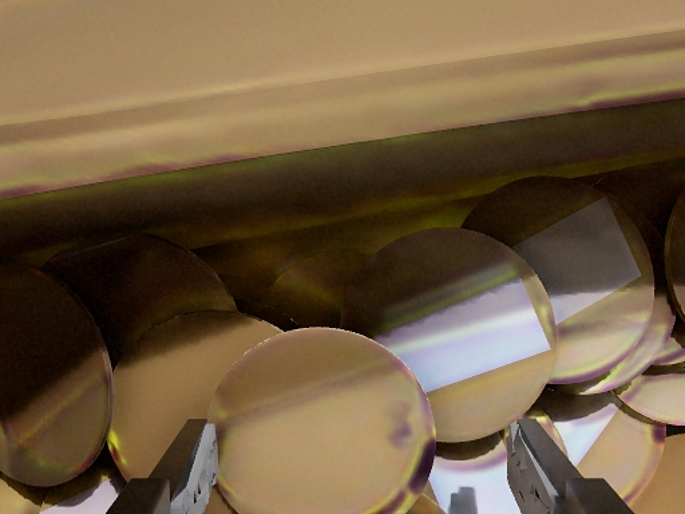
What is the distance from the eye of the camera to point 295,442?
0.189 metres

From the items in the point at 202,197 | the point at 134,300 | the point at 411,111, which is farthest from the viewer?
the point at 134,300

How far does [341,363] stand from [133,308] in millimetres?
53

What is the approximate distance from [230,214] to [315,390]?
4.8 centimetres

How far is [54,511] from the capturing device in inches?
7.95

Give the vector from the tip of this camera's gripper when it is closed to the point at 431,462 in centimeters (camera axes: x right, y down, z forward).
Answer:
(1.7, 0.4, 0.7)

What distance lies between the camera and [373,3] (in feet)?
0.539

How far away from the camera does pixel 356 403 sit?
187 millimetres

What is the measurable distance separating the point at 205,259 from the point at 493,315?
9.0 cm

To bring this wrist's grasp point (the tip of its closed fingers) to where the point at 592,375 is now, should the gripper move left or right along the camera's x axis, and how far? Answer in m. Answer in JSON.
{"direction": "right", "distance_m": 0.061}

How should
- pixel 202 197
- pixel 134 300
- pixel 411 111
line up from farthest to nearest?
1. pixel 134 300
2. pixel 202 197
3. pixel 411 111

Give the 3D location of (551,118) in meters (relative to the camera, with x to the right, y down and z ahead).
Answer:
(0.042, -0.028, 0.153)

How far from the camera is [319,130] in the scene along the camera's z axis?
0.473 ft

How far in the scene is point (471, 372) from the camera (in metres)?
0.199

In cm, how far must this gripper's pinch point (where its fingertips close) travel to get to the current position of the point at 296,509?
2.6

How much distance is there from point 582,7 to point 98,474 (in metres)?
0.165

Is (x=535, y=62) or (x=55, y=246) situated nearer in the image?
(x=535, y=62)

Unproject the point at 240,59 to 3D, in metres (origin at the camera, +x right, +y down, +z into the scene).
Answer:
(-0.020, -0.039, 0.154)

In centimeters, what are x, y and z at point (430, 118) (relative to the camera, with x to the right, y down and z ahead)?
(1.7, -2.6, 14.7)

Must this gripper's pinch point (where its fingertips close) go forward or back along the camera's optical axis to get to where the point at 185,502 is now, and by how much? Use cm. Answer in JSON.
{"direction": "back", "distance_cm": 3.5}

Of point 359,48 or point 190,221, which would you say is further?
point 190,221

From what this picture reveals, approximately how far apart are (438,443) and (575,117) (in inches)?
3.84

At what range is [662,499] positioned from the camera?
222 mm

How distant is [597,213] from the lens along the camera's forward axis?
0.211 m

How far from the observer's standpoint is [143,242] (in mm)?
185

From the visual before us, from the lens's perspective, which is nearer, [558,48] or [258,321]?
[558,48]
